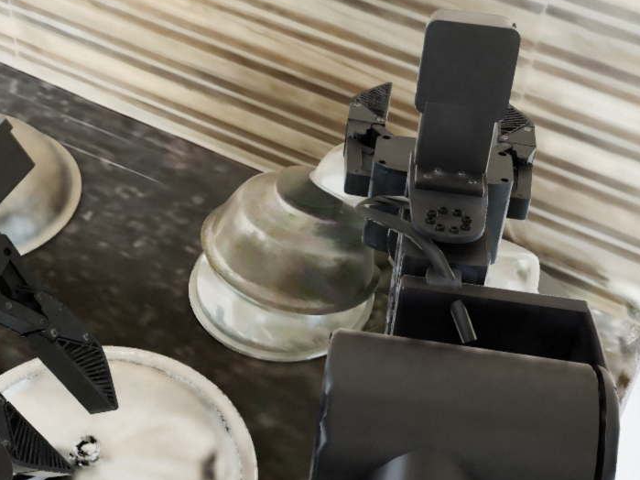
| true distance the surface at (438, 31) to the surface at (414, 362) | 172mm |
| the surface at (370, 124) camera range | 692mm |
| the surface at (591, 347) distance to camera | 478mm |
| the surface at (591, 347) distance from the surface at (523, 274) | 340mm |
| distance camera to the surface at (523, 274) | 815mm |
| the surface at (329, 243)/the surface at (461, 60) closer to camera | the surface at (461, 60) |
